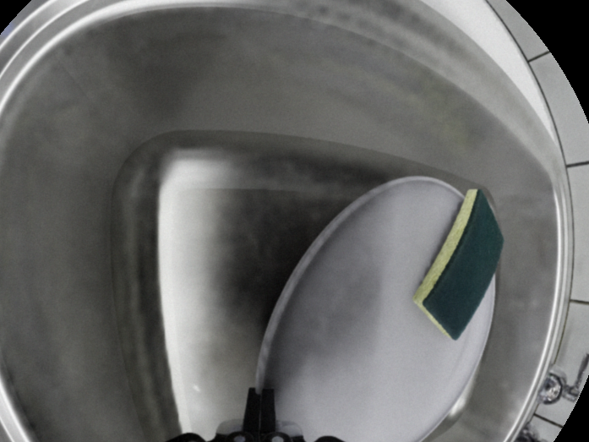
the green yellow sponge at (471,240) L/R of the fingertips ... right
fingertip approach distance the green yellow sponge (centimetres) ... 1.8
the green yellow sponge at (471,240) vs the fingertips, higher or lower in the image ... higher
